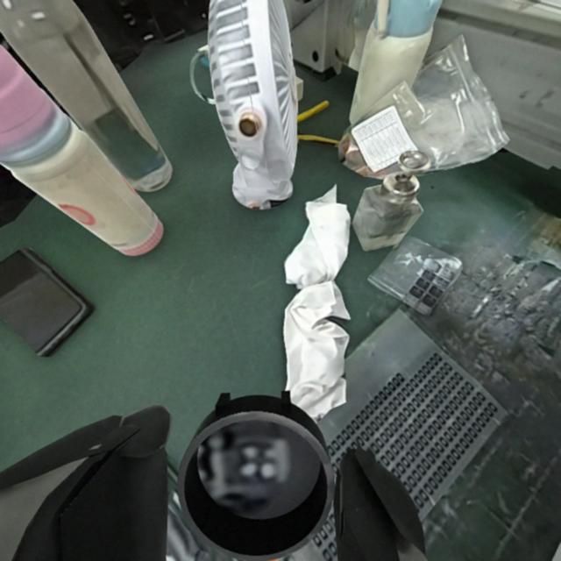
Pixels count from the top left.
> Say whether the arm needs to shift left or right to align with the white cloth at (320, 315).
Measured against the claw, the white cloth at (320, 315) lies right.
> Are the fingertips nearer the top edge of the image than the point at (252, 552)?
Yes.
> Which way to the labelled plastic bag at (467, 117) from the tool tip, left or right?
To grasp the labelled plastic bag at (467, 117), the jaws have to slide right.
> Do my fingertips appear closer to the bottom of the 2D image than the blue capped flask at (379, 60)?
Yes.
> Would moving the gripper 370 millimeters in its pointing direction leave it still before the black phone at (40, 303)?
No
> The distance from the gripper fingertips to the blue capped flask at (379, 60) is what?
Right now, the blue capped flask at (379, 60) is 42.9 centimeters from the gripper tips.
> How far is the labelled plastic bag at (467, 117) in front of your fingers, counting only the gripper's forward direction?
Along the gripper's pointing direction, the labelled plastic bag at (467, 117) lies ahead of the fingertips by 22.5 centimeters.
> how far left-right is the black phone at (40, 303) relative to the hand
I need to move sideways to line up with the black phone at (40, 303), and the move is 28.9 centimeters to the left.
